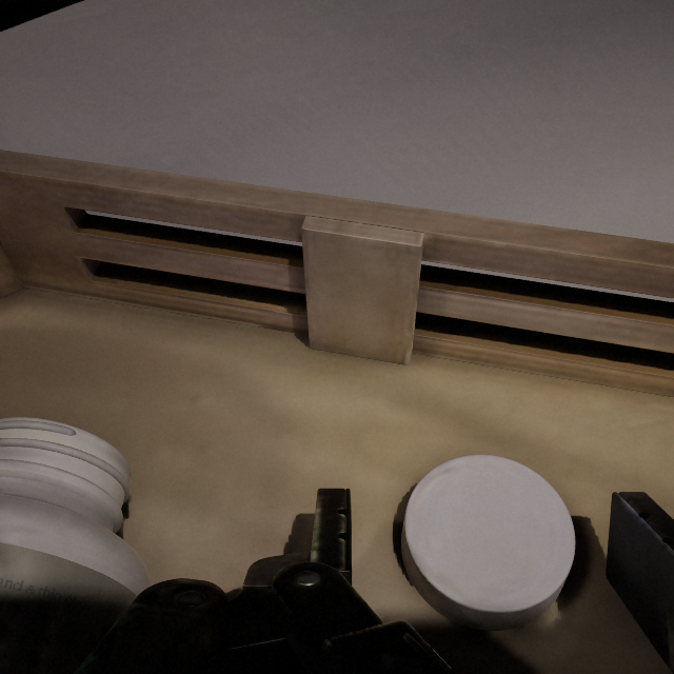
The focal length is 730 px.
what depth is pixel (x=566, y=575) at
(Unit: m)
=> About 0.16 meters
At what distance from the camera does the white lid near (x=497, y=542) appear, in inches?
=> About 7 inches
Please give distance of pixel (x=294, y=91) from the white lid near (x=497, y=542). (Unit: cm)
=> About 22 centimeters
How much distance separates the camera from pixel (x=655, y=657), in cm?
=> About 16 centimeters
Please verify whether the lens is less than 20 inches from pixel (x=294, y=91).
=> Yes
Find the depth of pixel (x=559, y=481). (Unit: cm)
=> About 19 centimeters
